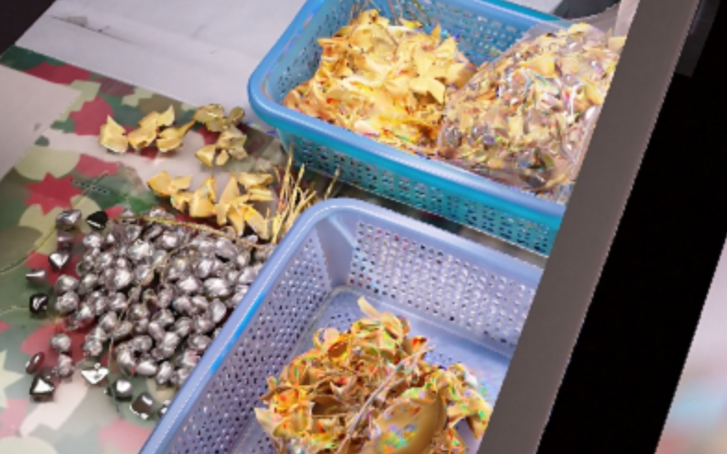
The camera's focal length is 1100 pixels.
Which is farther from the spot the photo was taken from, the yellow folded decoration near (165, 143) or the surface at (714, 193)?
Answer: My answer is the surface at (714, 193).
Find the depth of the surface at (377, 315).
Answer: Close to 0.69 metres.
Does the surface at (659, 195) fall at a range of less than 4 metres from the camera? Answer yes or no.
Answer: Yes
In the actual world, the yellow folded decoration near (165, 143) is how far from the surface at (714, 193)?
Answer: Looks like 1.29 metres.
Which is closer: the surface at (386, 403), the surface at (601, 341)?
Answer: The surface at (386, 403) is nearer.
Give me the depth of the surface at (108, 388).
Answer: The depth is 0.70 metres.
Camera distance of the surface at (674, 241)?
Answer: That's 1.80 metres.
